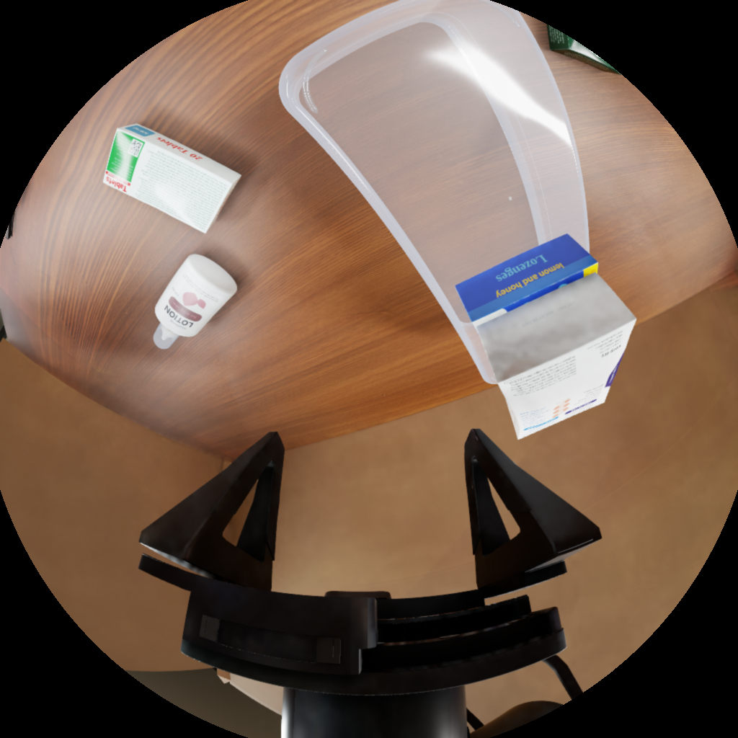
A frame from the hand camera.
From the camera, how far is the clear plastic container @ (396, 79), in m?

About 0.058m

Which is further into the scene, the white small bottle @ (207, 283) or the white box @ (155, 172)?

The white small bottle

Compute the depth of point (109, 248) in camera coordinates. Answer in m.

About 0.168m

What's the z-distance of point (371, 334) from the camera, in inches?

About 12.7in

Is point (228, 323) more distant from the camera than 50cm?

No

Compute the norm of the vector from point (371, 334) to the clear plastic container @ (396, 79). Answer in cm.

About 27.3cm

